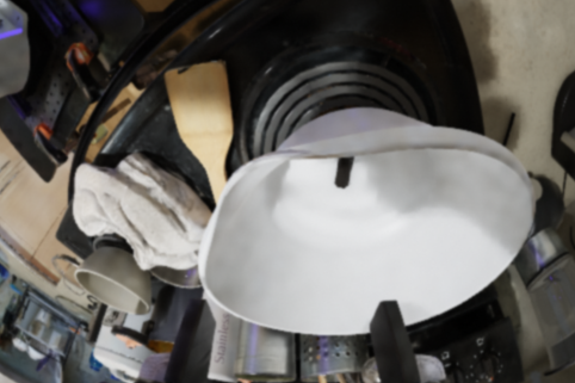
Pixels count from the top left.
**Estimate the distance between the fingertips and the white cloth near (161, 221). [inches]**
8 in

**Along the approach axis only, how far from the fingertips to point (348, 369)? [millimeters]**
57 mm

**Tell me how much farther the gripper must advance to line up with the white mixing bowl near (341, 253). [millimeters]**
172 mm

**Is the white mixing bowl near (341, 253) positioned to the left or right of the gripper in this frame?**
right

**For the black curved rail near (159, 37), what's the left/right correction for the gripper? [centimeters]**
left by 15 cm

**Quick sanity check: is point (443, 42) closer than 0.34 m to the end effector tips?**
yes

